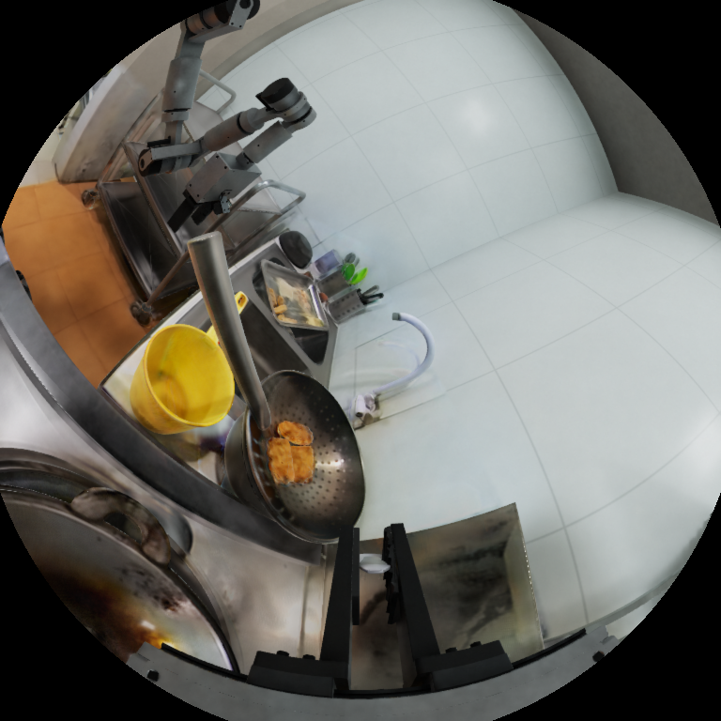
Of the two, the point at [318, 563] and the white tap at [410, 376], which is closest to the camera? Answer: The point at [318, 563].
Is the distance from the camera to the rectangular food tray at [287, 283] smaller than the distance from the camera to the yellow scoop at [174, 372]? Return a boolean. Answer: False
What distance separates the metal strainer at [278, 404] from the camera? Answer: 45.0 cm.
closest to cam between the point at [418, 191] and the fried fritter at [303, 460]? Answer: The fried fritter at [303, 460].
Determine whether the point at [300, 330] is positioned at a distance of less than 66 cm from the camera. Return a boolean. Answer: False
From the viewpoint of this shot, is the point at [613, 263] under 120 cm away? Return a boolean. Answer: True
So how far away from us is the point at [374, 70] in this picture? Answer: 72.3 cm.
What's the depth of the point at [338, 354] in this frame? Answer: 107.6 cm.
